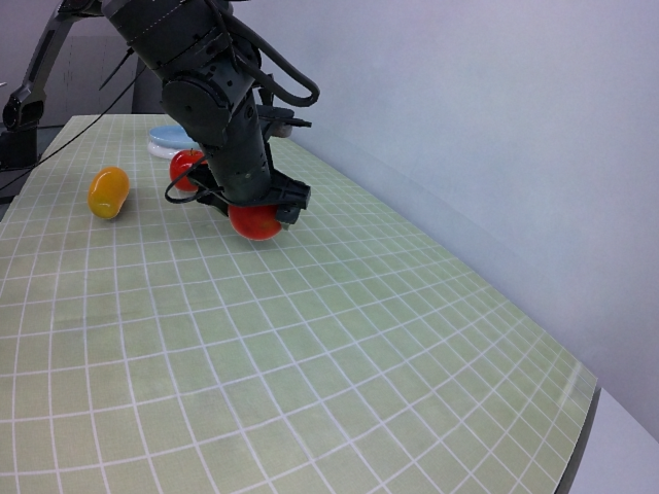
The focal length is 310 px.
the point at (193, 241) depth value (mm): 411
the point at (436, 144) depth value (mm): 619
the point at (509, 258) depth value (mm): 516
